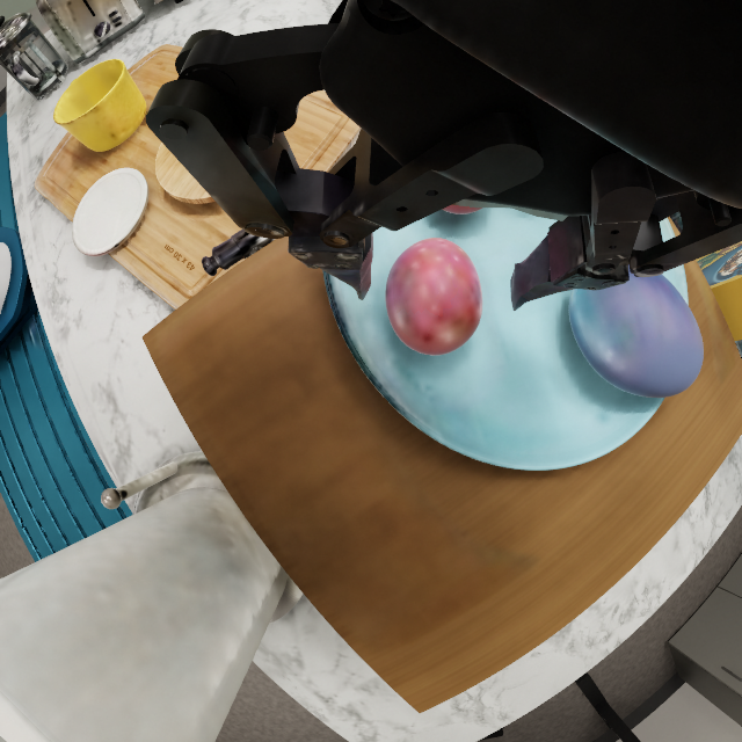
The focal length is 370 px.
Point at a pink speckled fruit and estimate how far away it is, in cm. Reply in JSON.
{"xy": [442, 277], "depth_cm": 17.0}
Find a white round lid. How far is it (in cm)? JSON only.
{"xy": [97, 227], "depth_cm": 32.4}
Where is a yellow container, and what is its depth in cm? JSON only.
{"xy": [110, 121], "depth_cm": 29.7}
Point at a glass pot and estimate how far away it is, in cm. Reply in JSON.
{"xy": [60, 81], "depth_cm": 37.0}
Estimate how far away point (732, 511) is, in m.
0.339
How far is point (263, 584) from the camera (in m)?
0.237
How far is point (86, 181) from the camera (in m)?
0.339
